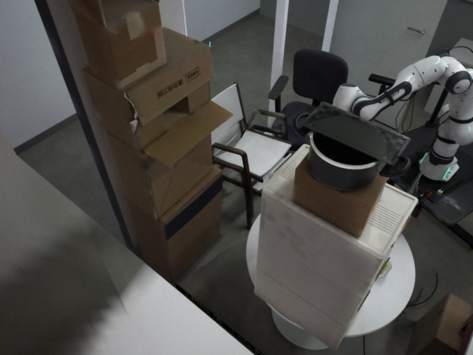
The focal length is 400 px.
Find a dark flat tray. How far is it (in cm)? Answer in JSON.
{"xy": [385, 149], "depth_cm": 116.6}
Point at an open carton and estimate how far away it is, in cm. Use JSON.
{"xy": [172, 122], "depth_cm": 205.9}
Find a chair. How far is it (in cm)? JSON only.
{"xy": [262, 152], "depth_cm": 300.4}
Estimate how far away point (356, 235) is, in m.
1.278
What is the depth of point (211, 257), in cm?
301.5
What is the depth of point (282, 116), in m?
2.889
